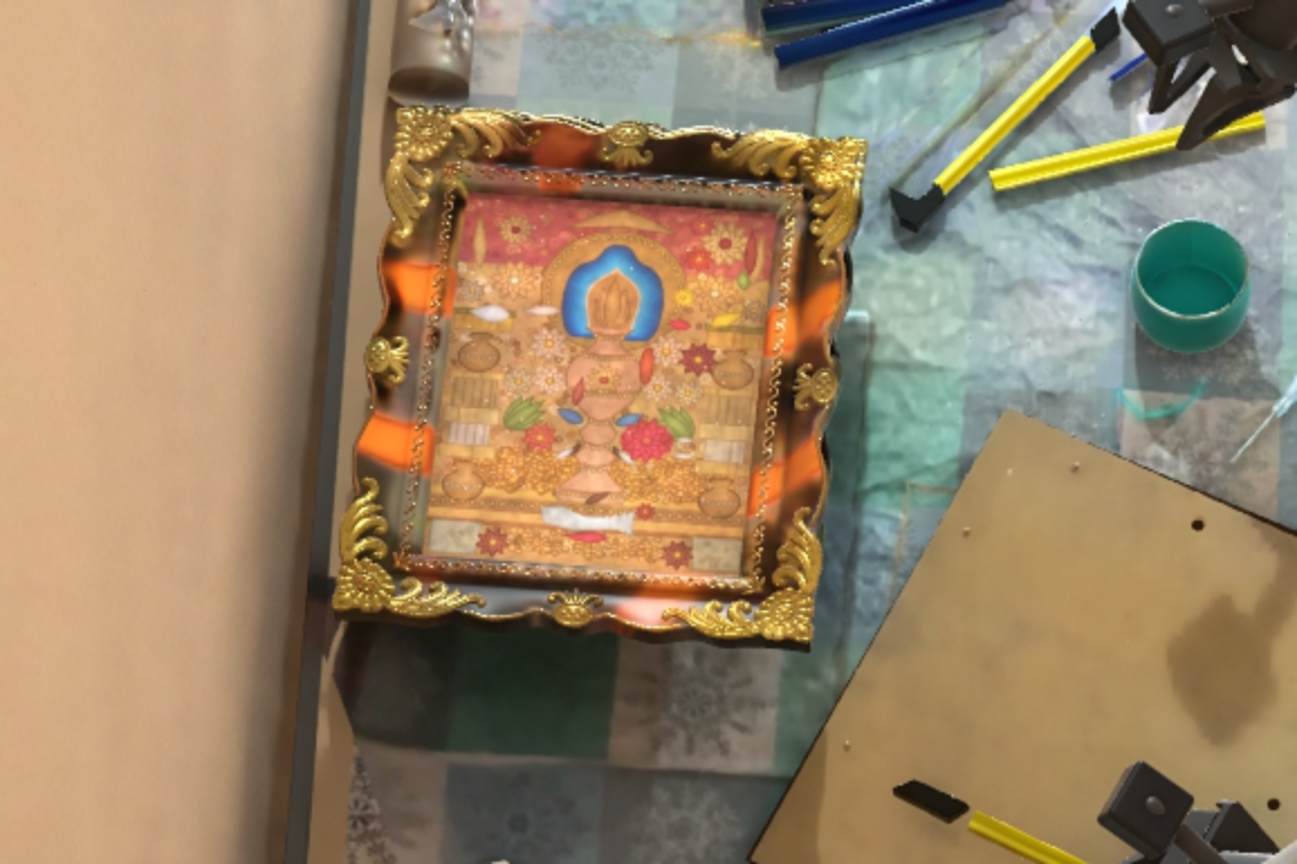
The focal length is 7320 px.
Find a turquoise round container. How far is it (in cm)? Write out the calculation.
Position in the image: (1183, 295)
Edge pixels: (1190, 219), (1190, 352)
Apparent size = 352 − 219 = 133 px
Real size ≈ 8.4 cm
Distance from the camera = focal length × real size / apparent size = 7320 × 8.4 / 133 = 462.3 cm
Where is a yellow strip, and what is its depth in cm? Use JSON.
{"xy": [1019, 176], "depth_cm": 465.8}
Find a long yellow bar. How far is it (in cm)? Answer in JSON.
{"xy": [927, 205], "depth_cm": 464.2}
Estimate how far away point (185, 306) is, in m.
4.138
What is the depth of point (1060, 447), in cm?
455.5
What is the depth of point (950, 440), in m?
4.580
